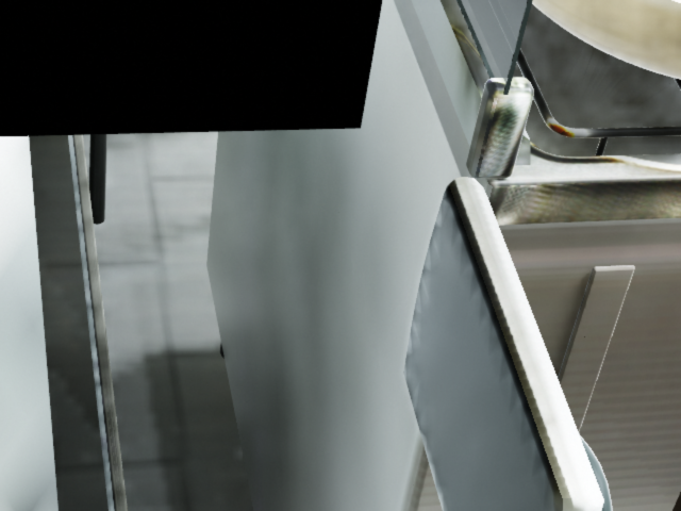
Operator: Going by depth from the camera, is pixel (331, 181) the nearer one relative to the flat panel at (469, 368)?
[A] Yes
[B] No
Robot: B
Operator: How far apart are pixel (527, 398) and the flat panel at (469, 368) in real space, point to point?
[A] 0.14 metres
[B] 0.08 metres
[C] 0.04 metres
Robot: C
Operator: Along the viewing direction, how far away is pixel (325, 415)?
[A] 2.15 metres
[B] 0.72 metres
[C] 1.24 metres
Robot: C
